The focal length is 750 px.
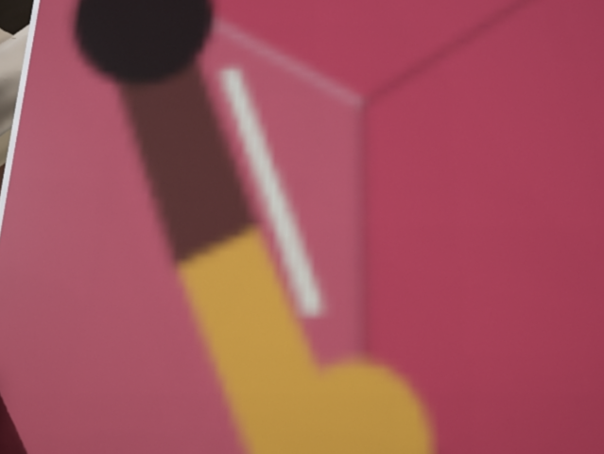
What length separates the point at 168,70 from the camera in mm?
60

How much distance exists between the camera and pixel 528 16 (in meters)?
0.063

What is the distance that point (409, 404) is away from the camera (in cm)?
5.1

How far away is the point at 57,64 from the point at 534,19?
0.039 meters

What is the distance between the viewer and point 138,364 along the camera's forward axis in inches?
2.04

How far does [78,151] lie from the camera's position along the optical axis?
0.190ft

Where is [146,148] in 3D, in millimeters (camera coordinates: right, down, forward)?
(-12, -6, 58)

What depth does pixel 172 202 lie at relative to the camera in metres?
0.056

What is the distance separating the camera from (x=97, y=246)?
0.181 feet

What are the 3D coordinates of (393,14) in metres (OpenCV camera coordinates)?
(0.008, -0.018, 0.063)

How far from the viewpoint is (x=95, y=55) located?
61 mm

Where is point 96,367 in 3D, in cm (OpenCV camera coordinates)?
(-1.4, 1.0, 5.2)

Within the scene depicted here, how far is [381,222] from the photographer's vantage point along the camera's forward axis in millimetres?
56

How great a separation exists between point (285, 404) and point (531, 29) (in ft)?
0.120

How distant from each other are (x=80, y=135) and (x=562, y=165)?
37mm
